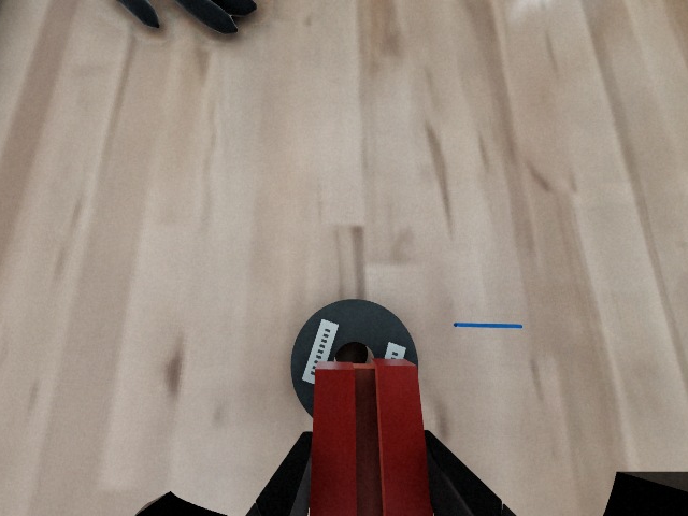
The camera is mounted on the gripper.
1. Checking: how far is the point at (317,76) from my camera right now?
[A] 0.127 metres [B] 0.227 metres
B
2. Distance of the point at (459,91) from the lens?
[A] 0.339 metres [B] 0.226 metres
B
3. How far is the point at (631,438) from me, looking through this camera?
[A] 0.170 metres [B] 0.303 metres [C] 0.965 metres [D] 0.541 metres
A
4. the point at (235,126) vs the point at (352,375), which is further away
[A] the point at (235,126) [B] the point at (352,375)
A
